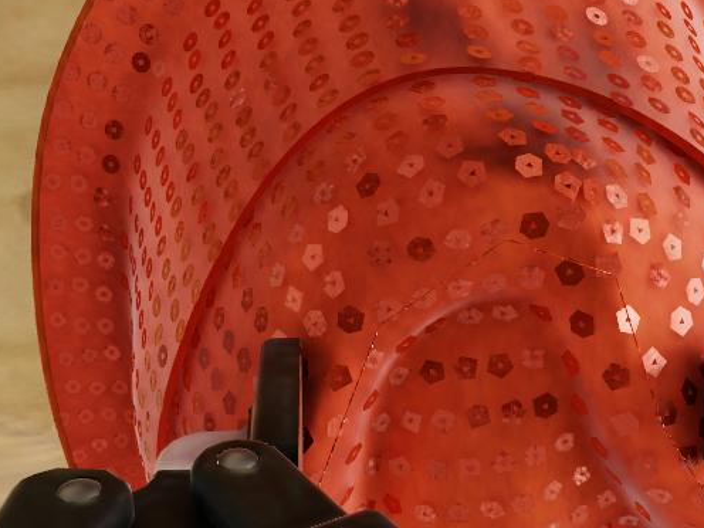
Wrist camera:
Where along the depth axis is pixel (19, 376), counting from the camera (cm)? around 33.1 centimeters
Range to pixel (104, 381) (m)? around 0.257 meters
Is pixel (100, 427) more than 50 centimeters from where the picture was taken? no
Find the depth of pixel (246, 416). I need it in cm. around 17.6 centimeters
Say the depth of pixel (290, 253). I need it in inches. around 6.6 inches
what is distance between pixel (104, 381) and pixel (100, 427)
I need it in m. around 0.014 meters
